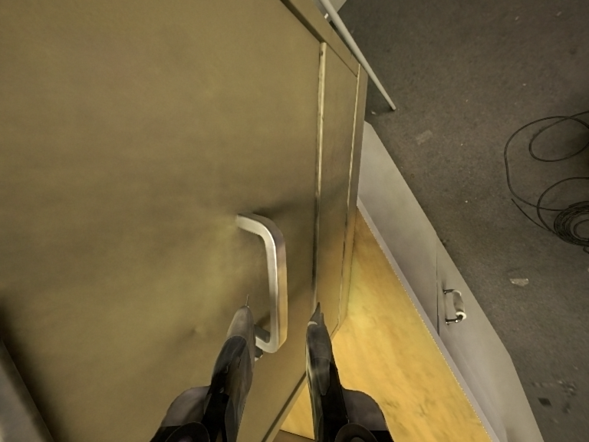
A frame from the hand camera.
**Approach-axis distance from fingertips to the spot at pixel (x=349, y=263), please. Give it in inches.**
8 in

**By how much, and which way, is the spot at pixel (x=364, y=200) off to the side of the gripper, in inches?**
6 in right

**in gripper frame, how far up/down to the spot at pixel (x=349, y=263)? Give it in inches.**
3 in down

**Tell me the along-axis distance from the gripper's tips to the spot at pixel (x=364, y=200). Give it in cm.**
32 cm

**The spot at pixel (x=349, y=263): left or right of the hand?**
right

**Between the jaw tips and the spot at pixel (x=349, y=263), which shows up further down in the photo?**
the jaw tips

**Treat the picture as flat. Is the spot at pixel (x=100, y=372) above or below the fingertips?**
below

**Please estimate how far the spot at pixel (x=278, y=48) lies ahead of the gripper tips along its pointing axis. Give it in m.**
0.06 m

